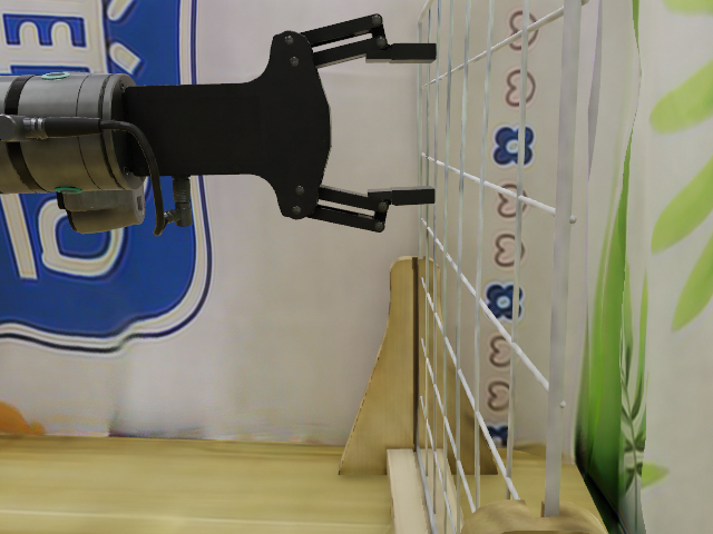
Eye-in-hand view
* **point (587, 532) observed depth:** 6 in
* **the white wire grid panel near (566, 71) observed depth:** 6 in
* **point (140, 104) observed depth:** 12 in
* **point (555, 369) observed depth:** 6 in
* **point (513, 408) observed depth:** 8 in
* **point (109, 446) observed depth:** 24 in
